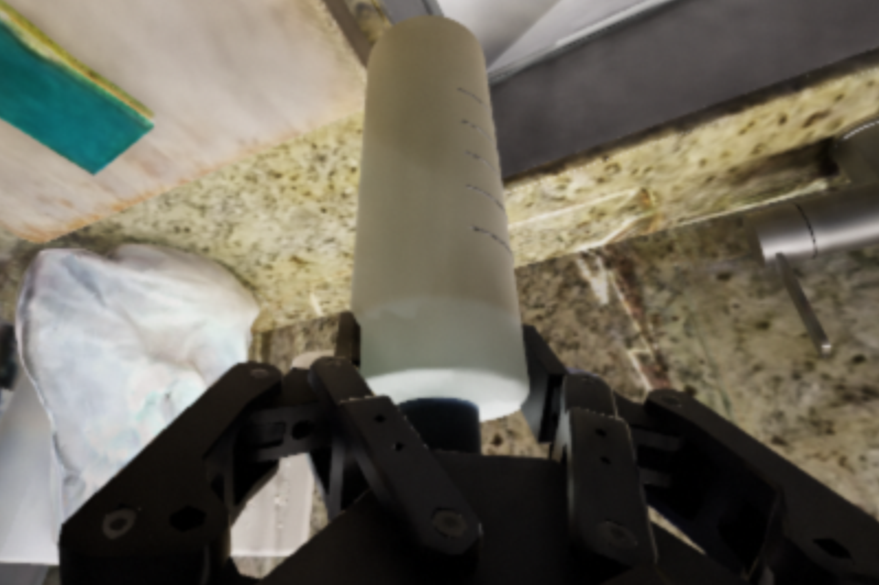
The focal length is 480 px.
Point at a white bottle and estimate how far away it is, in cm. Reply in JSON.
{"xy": [405, 284], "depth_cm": 15.0}
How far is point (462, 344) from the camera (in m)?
0.137
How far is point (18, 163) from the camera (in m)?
0.365
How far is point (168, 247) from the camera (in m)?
0.513
